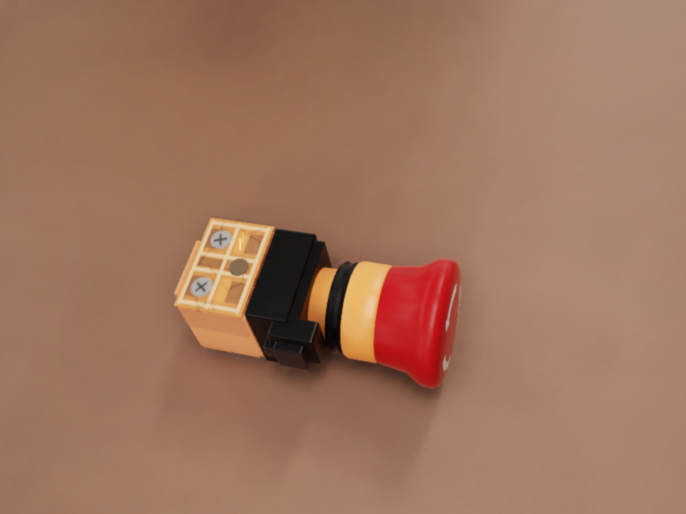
In this picture, how far from the camera is the point at column 648, row 68, in metres?
Answer: 0.314 meters
Is distance camera to the point at column 600, row 313 smaller than 0.6 meters? Reply YES or NO.
Answer: YES
What depth would a depth sensor at the camera report for the point at column 121, row 372, in metres?
Answer: 0.264 meters
Say how much deeper the point at column 21, row 324 sits than the point at column 307, row 270. Measure in metres.
Answer: 0.038 meters
The point at column 501, row 346 is how far from the camera, in metres?
Answer: 0.256 meters
I'd like the distance from the camera to the point at column 450, row 215. Measure in metres.
Answer: 0.285 meters
Taking depth into account, what's the distance between the point at column 121, row 372 and the point at column 648, row 68, in metres?
Answer: 0.224 meters
I want to know how far the point at column 21, row 324 is from the point at column 600, row 313. Measure in metres.
Answer: 0.192 meters
